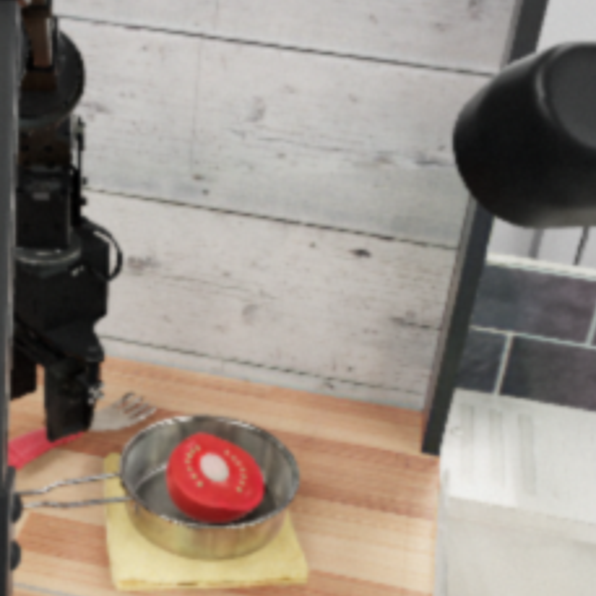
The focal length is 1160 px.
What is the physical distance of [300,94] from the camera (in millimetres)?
682

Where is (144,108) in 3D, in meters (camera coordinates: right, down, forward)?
(-0.092, -0.114, 0.698)

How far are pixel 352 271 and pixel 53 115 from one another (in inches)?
10.92

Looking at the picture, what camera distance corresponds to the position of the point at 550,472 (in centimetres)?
73.2

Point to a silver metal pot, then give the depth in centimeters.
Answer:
(248, 534), 60.7 centimeters

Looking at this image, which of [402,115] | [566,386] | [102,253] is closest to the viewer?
[102,253]

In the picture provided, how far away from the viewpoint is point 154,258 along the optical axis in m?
0.745

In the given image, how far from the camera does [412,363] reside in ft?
2.480

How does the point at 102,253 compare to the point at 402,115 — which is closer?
the point at 102,253

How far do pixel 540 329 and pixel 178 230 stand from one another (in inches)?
9.60

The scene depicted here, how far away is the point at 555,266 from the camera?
2.486 feet

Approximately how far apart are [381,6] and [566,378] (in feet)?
0.938

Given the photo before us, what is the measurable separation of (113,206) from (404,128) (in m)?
0.188

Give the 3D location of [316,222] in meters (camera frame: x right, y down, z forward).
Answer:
(0.010, -0.046, 0.718)

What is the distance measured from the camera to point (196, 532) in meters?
0.597

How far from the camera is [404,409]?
77.3 centimetres

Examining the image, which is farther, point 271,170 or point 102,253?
point 271,170

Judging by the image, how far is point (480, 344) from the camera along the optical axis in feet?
2.581

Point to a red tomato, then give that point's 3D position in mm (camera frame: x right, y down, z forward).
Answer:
(196, 469), at (-55, 94, 628)
